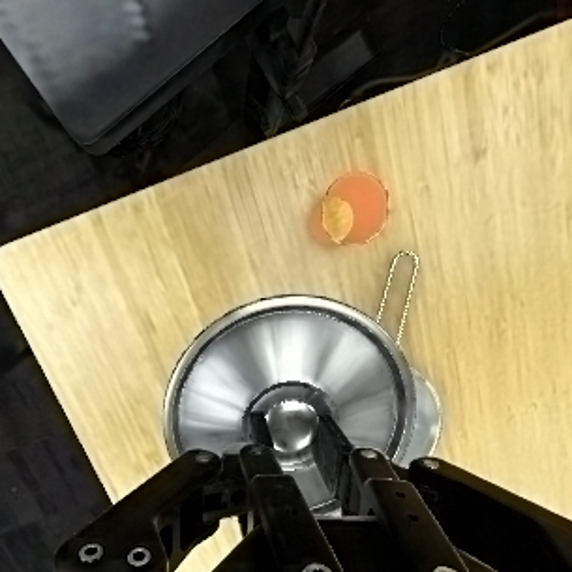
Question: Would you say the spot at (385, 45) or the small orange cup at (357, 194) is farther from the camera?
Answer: the spot at (385, 45)

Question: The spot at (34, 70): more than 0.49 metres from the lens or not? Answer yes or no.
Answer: no

